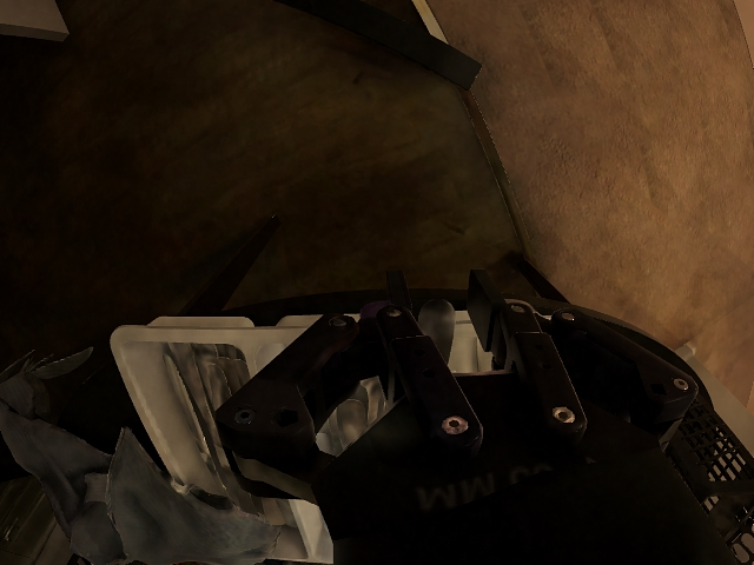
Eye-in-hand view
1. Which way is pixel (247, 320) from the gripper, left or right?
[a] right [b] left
b
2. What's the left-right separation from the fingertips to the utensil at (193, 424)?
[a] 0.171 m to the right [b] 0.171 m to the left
b
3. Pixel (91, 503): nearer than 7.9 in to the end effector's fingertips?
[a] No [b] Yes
a
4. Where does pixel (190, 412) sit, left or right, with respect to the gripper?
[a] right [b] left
b
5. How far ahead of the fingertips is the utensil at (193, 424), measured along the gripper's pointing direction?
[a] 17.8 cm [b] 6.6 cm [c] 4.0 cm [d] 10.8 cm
c
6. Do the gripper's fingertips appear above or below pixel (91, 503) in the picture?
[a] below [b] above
b
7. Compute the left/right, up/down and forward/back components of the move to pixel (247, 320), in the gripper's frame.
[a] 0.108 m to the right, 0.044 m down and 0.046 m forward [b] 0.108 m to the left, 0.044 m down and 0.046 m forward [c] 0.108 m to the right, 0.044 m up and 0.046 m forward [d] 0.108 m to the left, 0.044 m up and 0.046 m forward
b
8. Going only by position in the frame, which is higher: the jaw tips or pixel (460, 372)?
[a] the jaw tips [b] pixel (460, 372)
a
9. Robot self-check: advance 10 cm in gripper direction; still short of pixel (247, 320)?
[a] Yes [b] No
b
